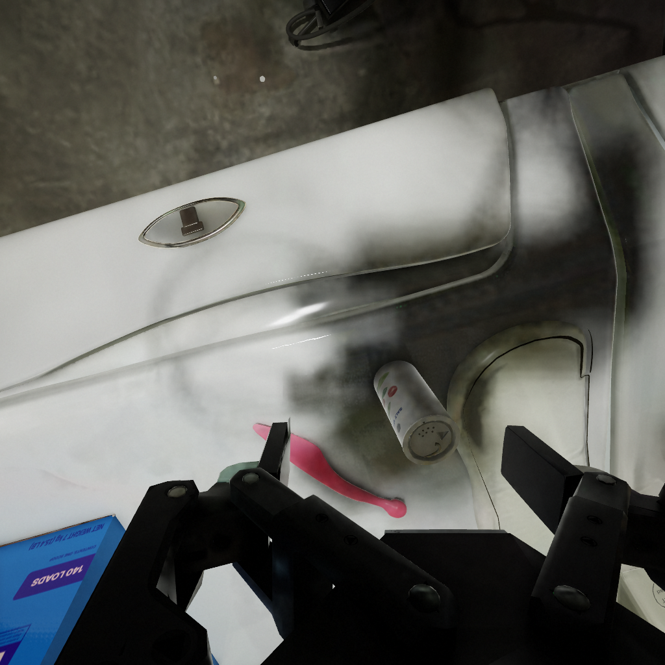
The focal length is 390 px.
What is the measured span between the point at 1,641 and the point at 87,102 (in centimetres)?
115.7

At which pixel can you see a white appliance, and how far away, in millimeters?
(376,175), 333 millimeters

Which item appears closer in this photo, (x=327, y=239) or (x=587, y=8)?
(x=327, y=239)

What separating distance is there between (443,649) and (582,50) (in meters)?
1.444

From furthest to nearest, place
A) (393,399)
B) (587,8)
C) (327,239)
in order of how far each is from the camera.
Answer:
(587,8) > (327,239) > (393,399)

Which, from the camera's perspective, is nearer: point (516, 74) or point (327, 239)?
point (327, 239)

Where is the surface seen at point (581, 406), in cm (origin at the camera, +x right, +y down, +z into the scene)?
(23.7, 7.1, 37.1)

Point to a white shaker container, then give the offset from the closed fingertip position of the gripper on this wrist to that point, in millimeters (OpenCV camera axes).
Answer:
(419, 402), offset (37, 8, 113)

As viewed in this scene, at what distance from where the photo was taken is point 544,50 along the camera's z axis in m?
1.048

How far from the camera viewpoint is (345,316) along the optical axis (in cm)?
33.9

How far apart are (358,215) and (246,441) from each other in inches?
9.00

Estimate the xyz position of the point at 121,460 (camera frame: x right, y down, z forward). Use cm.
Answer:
(-19.5, 11.8, 36.1)

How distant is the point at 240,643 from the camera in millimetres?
477

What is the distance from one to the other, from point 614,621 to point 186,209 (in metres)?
0.355

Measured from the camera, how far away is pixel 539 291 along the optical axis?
32.8 cm

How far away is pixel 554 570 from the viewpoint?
0.073m

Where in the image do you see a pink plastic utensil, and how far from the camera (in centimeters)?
[321,471], 37.3 centimeters

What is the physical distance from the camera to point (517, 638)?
2.60 inches

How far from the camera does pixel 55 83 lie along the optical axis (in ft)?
3.230

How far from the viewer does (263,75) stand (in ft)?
3.329
